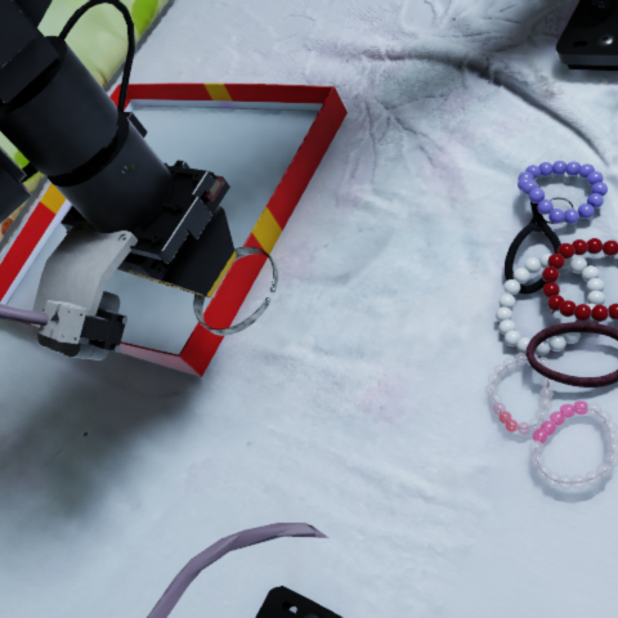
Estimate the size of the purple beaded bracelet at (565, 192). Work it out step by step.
Actual size ≈ 5.1 cm
Edge pixels: (524, 192), (607, 192)
Size in the image = 607 - 524 = 83 px
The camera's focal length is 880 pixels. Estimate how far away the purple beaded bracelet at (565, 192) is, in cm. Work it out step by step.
Distance = focal length · actual size / size in the image = 880 · 5.1 / 83 = 54.1 cm
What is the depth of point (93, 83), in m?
0.467
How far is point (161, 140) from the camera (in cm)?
85.6
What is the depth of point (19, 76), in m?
0.417
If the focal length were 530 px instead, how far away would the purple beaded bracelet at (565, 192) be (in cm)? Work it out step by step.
Distance = focal length · actual size / size in the image = 530 · 5.1 / 83 = 32.6 cm
